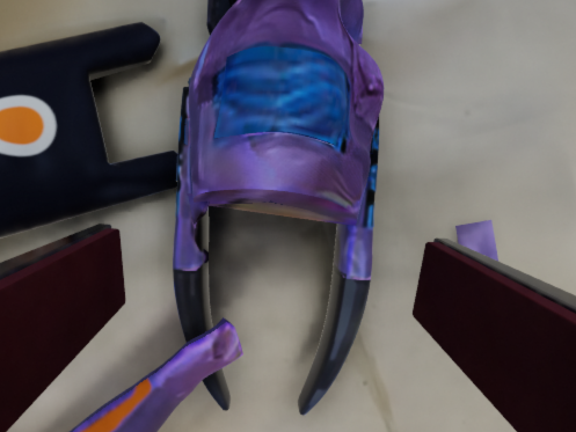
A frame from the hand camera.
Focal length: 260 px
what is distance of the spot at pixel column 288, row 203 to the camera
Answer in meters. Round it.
I'd say 0.07 m.
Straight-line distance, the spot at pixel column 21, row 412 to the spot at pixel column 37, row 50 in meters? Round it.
I get 0.12 m.
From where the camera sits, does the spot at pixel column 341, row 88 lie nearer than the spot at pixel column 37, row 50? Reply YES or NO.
YES
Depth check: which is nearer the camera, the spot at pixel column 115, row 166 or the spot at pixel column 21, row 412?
The spot at pixel column 21, row 412 is nearer the lens.
